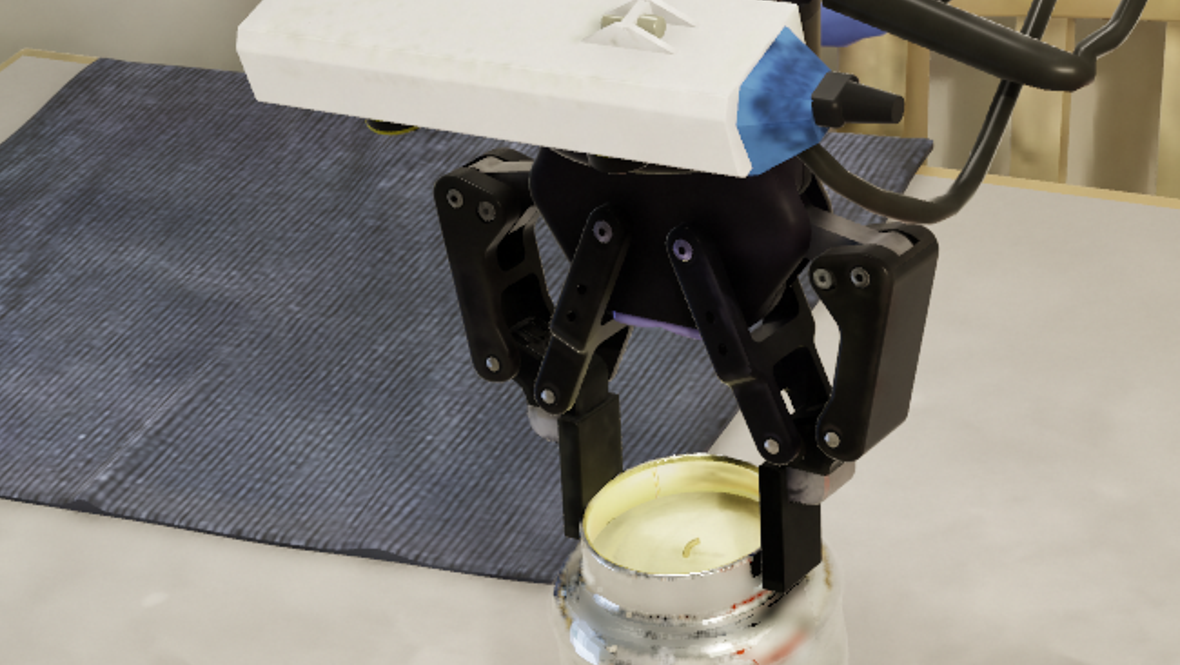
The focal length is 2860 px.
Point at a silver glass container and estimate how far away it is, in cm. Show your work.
Location: (663, 660)
Endpoints: (548, 618), (842, 607)
Apparent size = sqrt((842 - 548)^2 + (618 - 607)^2) = 294 px
Actual size: about 8.2 cm
Distance = focal length * actual size / apparent size = 2860 * 8.2 / 294 = 79.8 cm
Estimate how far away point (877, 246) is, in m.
0.708
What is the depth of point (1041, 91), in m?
1.182
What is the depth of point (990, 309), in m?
1.071
